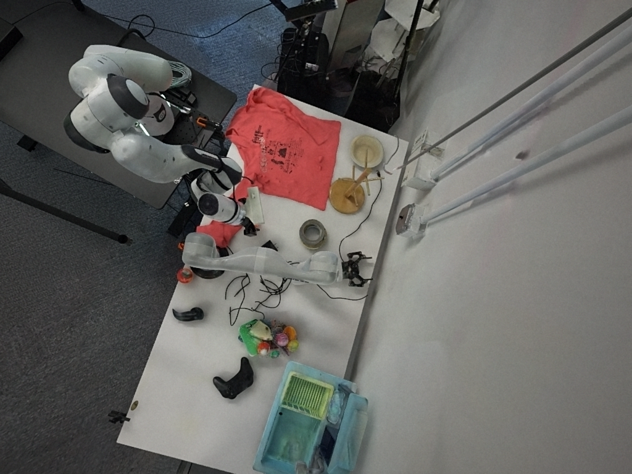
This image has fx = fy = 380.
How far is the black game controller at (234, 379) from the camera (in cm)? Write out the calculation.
Physical span ≈ 14.6 cm
Edges: (219, 391), (251, 368)
Span in the image = √((251 - 219)² + (391 - 368)²) = 39 px
Distance from the camera = focal length × physical span / span in the image = 380 × 14.6 / 39 = 142.3 cm
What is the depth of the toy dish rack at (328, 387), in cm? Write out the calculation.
Physical span ≈ 18.4 cm
Edges: (283, 387), (329, 403)
Span in the image = √((329 - 283)² + (403 - 387)²) = 49 px
Distance from the camera = focal length × physical span / span in the image = 380 × 18.4 / 49 = 142.7 cm
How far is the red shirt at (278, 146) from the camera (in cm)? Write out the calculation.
Physical span ≈ 46.6 cm
Edges: (231, 141), (336, 154)
Span in the image = √((336 - 231)² + (154 - 141)²) = 106 px
Distance from the camera = focal length × physical span / span in the image = 380 × 46.6 / 106 = 167.1 cm
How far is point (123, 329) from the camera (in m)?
2.13
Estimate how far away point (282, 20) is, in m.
2.60
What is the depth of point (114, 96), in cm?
88.3
